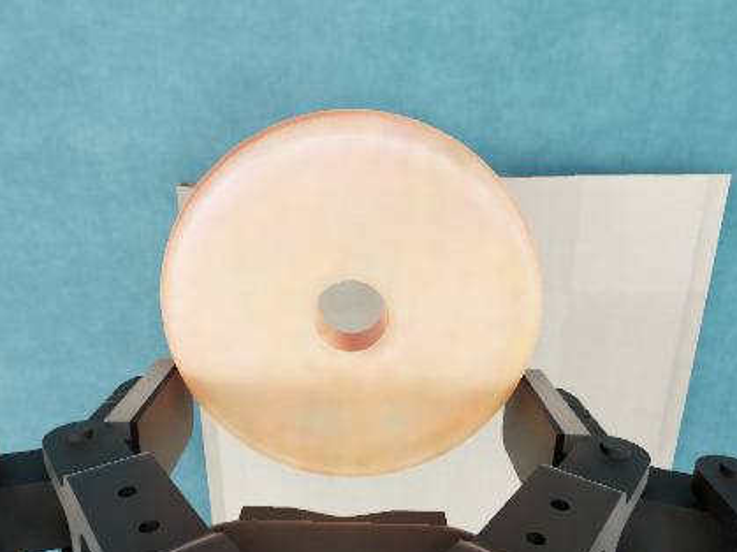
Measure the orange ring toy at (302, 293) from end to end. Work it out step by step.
Physical size ≈ 8.5 cm
Edges: (160, 293), (541, 293)
Size in the image = 541 - 160 = 381 px
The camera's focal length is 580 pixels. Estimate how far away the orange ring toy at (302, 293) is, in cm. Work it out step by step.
Distance = focal length * physical size / size in the image = 580 * 8.5 / 381 = 12.9 cm
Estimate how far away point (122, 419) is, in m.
0.112
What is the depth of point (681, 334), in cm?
25.5
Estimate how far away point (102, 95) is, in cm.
22.7
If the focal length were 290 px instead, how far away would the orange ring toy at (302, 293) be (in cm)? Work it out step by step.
Distance = focal length * physical size / size in the image = 290 * 8.5 / 381 = 6.5 cm
